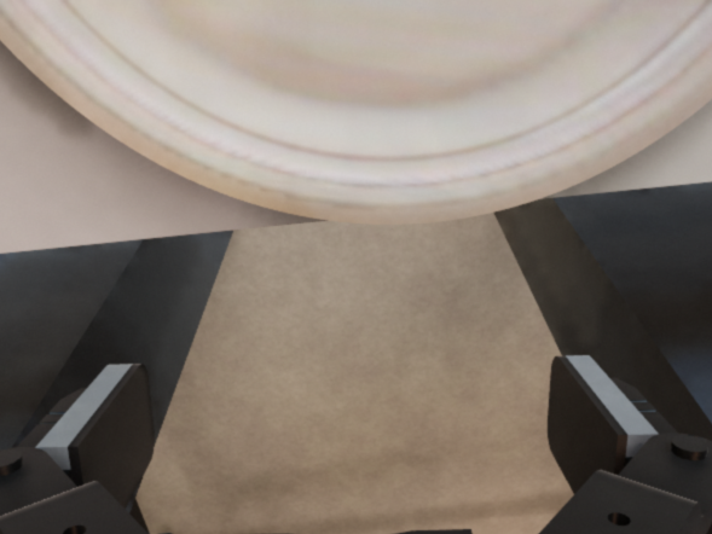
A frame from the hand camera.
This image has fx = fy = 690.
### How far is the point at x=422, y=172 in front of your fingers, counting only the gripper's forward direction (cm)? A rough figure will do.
4 cm.

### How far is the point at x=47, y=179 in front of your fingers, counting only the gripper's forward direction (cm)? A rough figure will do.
6 cm.

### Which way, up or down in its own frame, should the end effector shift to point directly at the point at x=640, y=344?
Down.

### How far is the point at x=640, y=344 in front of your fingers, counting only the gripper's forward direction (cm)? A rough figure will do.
24 cm.

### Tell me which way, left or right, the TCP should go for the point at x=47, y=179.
Left.

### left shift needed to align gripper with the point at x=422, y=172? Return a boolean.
False

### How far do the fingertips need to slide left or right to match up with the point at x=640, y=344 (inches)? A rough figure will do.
7 in right.

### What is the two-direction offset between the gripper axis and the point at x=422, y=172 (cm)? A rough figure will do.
2 cm right; 4 cm up.

